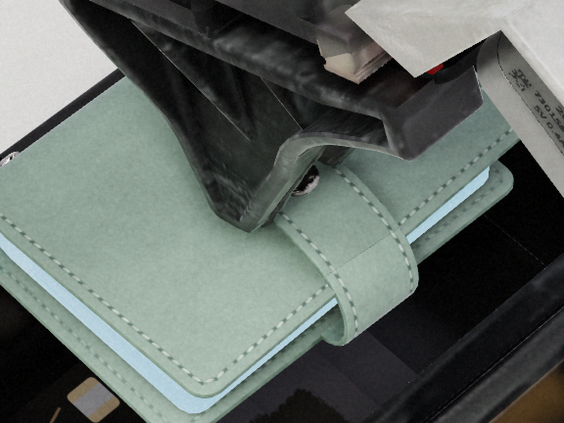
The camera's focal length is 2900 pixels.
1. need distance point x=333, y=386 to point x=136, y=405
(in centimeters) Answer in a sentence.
Taking depth into account, point x=333, y=386 and point x=136, y=405 are 11.9 cm apart.
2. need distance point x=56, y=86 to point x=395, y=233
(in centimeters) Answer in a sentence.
Taking depth into account, point x=56, y=86 and point x=395, y=233 are 19.4 cm apart.
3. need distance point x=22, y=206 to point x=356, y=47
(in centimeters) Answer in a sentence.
Taking depth into account, point x=22, y=206 and point x=356, y=47 are 14.8 cm apart.
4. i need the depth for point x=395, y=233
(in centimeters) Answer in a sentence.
The range from the camera to point x=395, y=233 is 62.3 cm.
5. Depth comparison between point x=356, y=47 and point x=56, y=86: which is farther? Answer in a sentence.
Of the pair point x=356, y=47 and point x=56, y=86, the one farther out is point x=56, y=86.
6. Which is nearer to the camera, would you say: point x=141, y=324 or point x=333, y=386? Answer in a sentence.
Of point x=141, y=324 and point x=333, y=386, the one in front from the camera's view is point x=141, y=324.
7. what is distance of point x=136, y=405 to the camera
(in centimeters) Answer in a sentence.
Measured from the camera, point x=136, y=405 is 61.9 cm away.
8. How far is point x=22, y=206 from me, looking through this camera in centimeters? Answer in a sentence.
Looking through the camera, point x=22, y=206 is about 62.5 cm away.
